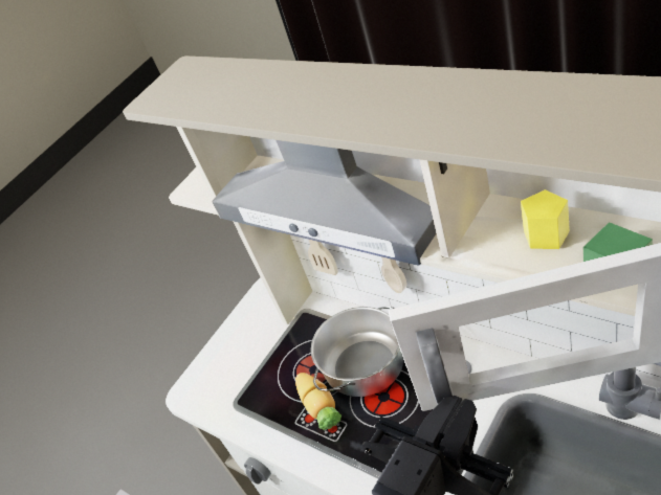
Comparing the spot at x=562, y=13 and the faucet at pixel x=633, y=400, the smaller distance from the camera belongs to the faucet at pixel x=633, y=400.
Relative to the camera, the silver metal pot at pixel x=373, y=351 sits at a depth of 0.96 m.
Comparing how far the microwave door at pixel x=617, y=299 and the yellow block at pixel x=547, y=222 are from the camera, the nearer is the microwave door.
